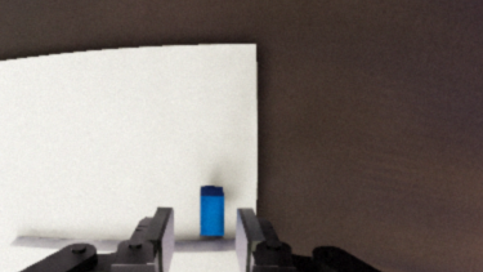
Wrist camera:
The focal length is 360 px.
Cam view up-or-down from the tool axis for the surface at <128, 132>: up
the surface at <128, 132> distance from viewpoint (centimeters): 19.2
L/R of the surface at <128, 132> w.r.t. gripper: left
